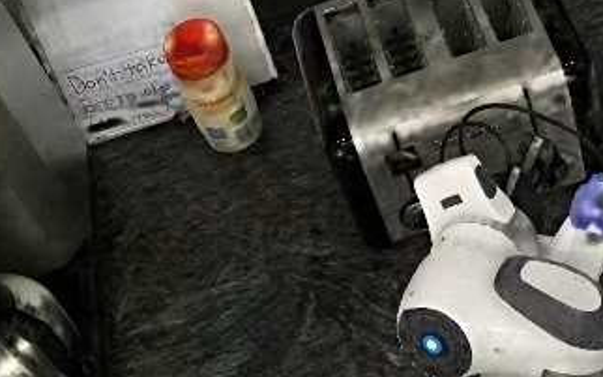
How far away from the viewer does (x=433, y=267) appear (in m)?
1.131

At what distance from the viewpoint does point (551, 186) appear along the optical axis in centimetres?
142.5

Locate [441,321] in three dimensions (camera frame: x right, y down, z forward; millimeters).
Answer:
(114, 109, 1085)

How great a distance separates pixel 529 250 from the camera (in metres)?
1.193

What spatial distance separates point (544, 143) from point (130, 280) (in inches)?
21.52

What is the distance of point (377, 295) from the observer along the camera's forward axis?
1.449m

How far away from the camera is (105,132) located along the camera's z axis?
171.9cm

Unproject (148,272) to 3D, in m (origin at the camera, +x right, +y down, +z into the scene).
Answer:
(-0.183, 0.101, 1.562)

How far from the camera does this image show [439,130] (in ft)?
4.454

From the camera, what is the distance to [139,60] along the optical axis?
167.2cm

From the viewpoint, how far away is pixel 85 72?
5.496 ft

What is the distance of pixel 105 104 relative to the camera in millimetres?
1699

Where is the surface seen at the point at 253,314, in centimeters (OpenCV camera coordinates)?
(-5.4, 14.1, 148.0)
